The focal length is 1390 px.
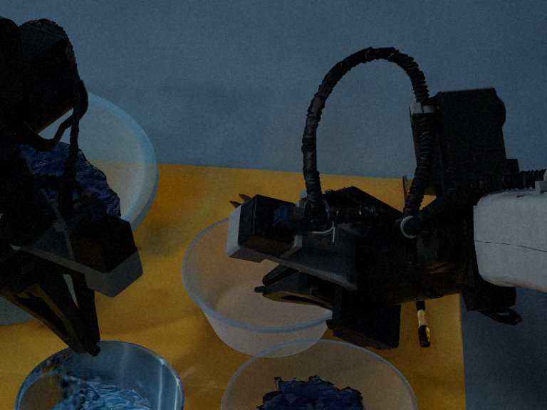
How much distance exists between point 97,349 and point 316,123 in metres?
0.274

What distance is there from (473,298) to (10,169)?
1.111 ft

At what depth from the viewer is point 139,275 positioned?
95.0cm

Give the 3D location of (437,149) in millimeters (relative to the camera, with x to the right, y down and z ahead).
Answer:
(106, -36, 900)

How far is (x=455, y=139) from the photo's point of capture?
879 mm

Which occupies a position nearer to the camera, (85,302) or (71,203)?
(71,203)

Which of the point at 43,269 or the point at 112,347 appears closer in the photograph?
the point at 43,269

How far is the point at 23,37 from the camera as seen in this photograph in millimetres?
1014

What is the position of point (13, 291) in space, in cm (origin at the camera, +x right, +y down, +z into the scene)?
(-18.0, 6.0, 96.4)

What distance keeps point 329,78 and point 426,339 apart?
36.1 cm

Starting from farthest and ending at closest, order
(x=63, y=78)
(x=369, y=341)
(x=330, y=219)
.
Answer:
(x=63, y=78), (x=369, y=341), (x=330, y=219)

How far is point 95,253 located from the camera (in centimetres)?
92.2

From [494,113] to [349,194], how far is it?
0.413 ft

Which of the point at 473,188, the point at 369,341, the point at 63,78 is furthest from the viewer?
the point at 63,78

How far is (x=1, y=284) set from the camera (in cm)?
95.7

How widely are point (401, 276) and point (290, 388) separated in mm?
205

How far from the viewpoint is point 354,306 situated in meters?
0.937

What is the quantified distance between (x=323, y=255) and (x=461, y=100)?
139 mm

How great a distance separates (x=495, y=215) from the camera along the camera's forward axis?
773 millimetres

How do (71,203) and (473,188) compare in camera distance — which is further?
(71,203)

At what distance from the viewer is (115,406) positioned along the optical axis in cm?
109.3

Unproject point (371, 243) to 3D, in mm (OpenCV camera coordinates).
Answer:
(66, 26, 936)

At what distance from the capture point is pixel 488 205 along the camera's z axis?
2.562ft
